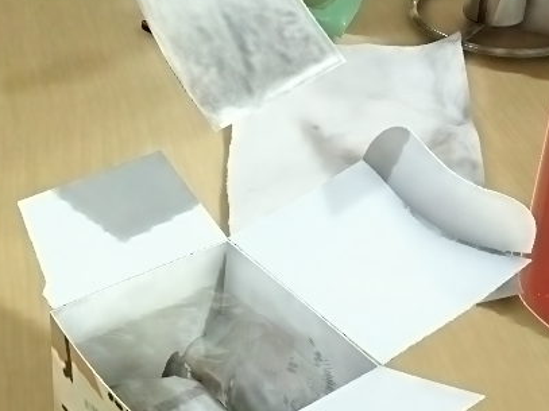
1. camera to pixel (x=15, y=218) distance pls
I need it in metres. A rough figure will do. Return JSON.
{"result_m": 0.59}
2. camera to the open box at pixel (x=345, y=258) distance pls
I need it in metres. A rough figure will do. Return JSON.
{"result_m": 0.39}
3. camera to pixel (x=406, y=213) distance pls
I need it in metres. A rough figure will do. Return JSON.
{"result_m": 0.41}
